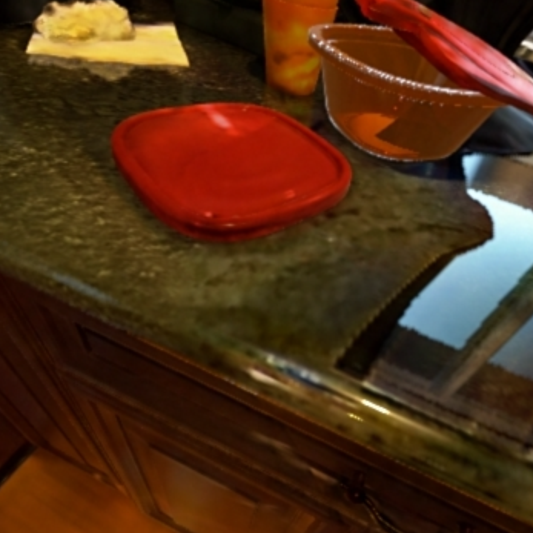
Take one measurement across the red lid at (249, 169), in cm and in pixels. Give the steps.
Actual size ≈ 16.0 cm
Edges: (126, 180), (347, 162)
Size in pixels = √((347 − 126)² + (180 − 162)²) = 222 px
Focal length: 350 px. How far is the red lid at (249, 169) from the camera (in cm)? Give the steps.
Distance from the camera = focal length × actual size / size in pixels = 350 × 16.0 / 222 = 25.2 cm
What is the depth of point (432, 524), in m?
0.256
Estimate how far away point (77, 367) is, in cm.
30.9
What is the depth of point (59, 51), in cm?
37.5
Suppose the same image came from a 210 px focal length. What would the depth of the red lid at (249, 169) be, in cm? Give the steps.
Distance from the camera = focal length × actual size / size in pixels = 210 × 16.0 / 222 = 15.1 cm
